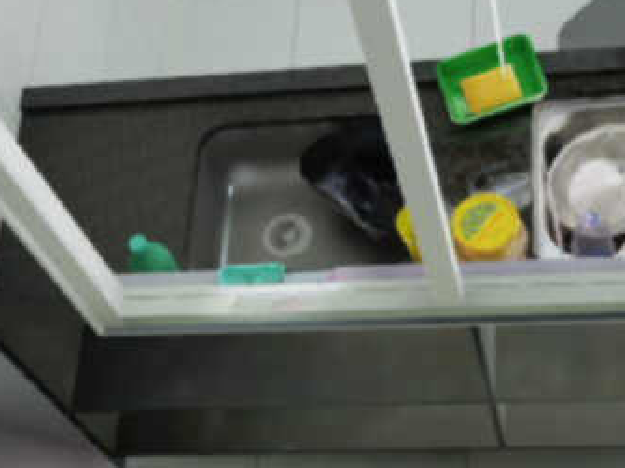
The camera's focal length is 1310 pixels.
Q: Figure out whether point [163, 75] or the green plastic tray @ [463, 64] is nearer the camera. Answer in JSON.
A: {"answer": "green plastic tray @ [463, 64]"}
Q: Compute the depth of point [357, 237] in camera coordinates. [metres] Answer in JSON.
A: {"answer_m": 2.89}
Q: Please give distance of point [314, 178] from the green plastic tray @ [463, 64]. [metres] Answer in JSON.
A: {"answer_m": 0.40}
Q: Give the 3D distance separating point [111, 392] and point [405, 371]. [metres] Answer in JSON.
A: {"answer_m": 0.72}
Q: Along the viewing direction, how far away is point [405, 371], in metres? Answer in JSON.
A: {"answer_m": 3.03}
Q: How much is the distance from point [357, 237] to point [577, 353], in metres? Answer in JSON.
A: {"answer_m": 0.57}
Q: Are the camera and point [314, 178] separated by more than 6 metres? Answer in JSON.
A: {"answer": false}
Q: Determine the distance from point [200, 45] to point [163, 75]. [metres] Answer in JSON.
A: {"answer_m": 0.24}
